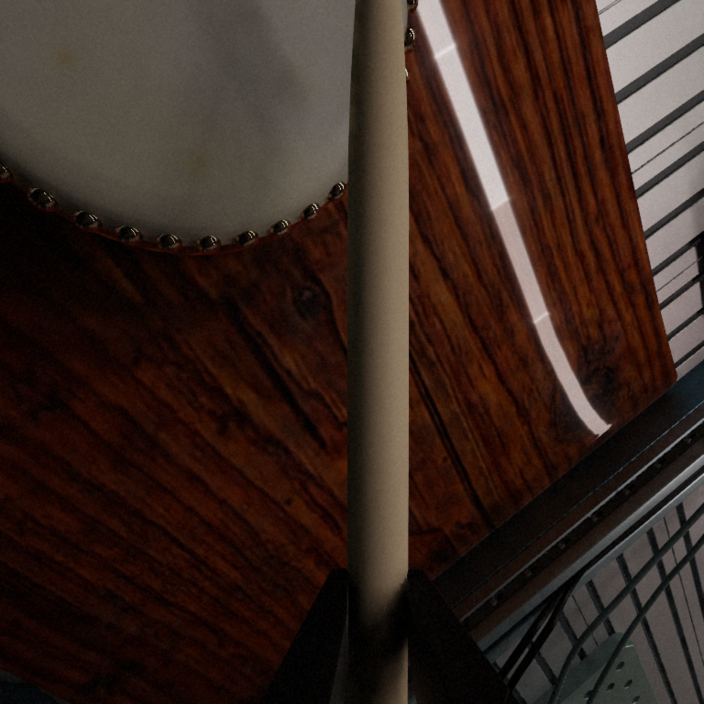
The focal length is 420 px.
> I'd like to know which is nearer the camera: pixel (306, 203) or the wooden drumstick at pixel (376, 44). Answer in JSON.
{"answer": "wooden drumstick at pixel (376, 44)"}
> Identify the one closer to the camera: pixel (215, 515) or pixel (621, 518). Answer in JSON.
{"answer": "pixel (215, 515)"}
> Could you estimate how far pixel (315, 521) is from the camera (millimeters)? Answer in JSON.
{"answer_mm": 344}
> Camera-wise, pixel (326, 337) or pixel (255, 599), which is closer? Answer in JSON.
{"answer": "pixel (326, 337)"}
